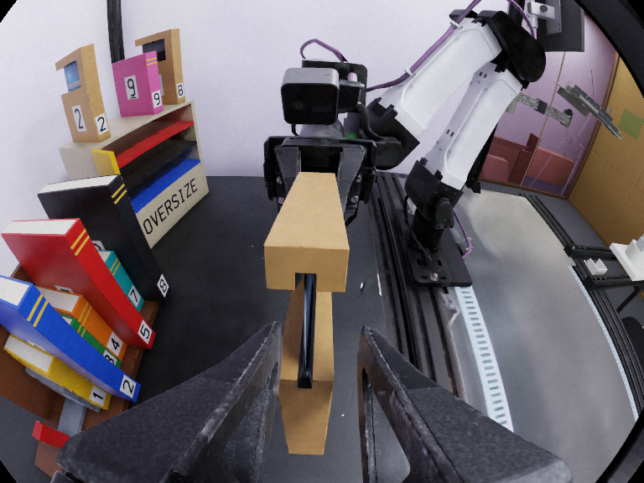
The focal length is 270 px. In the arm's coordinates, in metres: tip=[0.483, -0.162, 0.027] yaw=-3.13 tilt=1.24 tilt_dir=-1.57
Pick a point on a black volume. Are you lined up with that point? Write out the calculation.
Black volume: pixel (117, 231)
Where the gripper would land if lowered straight down: (317, 362)
Offset right in the image ≈ -0.244 m
Offset up in the image ≈ 0.145 m
Image right, in the arm's axes = (cos(yaw), sin(yaw)) = (cos(-3.13), sin(-3.13)) = (-1.000, -0.012)
Image up, in the arm's axes = (-sin(yaw), cos(yaw)) = (0.012, -1.000)
Move = offset right · image right + offset up · image up = -0.244 · (-1.000, -0.012) + 0.145 · (0.012, -1.000) = (0.246, -0.142) m
New position = tip + move = (0.483, -0.162) + (0.246, -0.142) = (0.729, -0.304) m
Distance to move = √(0.246² + (-0.142)²) = 0.284 m
Lined up (within 0.02 m)? 0.284 ≥ 0.02, so no
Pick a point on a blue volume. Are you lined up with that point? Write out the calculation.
Blue volume: pixel (76, 351)
Where the gripper would land if lowered straight down: (317, 362)
Offset right in the image ≈ -0.219 m
Offset up in the image ≈ -0.003 m
Image right, in the arm's axes = (cos(yaw), sin(yaw)) = (cos(-3.13), sin(-3.13)) = (-1.000, -0.012)
Image up, in the arm's axes = (-sin(yaw), cos(yaw)) = (0.012, -1.000)
Move = offset right · image right + offset up · image up = -0.219 · (-1.000, -0.012) + (-0.003) · (0.012, -1.000) = (0.219, 0.006) m
New position = tip + move = (0.483, -0.162) + (0.219, 0.006) = (0.702, -0.156) m
Distance to move = √(0.219² + 0.006²) = 0.219 m
Lined up (within 0.02 m)? 0.219 ≥ 0.02, so no
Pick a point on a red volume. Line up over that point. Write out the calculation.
Red volume: pixel (71, 253)
Where the gripper would land if lowered straight down: (317, 362)
Offset right in the image ≈ -0.228 m
Offset up in the image ≈ 0.066 m
Image right, in the arm's axes = (cos(yaw), sin(yaw)) = (cos(-3.13), sin(-3.13)) = (-1.000, -0.012)
Image up, in the arm's axes = (-sin(yaw), cos(yaw)) = (0.012, -1.000)
Move = offset right · image right + offset up · image up = -0.228 · (-1.000, -0.012) + 0.066 · (0.012, -1.000) = (0.229, -0.063) m
New position = tip + move = (0.483, -0.162) + (0.229, -0.063) = (0.712, -0.225) m
Distance to move = √(0.229² + (-0.063)²) = 0.238 m
Lined up already (within 0.02 m)? 0.238 ≥ 0.02, so no
